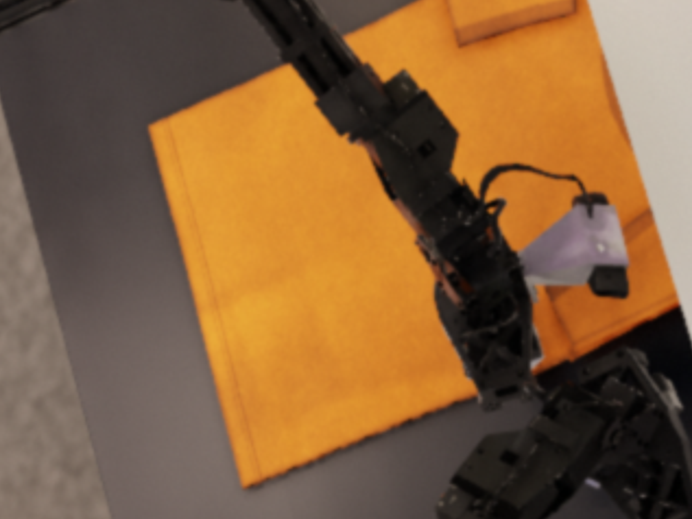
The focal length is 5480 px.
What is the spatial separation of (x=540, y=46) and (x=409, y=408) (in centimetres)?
30.3

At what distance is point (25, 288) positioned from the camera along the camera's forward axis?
5.383m

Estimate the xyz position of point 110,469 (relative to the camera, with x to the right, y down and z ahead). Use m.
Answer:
(-0.191, 0.170, 4.434)

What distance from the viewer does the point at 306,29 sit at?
406.2cm

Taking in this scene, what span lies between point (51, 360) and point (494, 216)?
1.354 m

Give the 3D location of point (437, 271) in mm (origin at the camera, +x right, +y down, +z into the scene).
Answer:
(69, 9, 4096)

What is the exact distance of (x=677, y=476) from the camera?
3967mm

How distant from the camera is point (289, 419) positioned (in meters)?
4.360

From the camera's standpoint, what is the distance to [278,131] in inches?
173.62

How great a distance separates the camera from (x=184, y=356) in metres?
4.420

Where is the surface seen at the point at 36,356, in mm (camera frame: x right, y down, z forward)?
(-303, 95, 5363)

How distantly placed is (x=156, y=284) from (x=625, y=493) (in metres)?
0.616

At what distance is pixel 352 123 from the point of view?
4071 mm

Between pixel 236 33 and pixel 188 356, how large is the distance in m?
0.267

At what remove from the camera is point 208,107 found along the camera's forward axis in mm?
4444

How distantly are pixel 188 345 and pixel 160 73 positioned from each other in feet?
0.757

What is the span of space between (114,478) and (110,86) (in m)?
0.327

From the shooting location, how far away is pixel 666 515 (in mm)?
3972
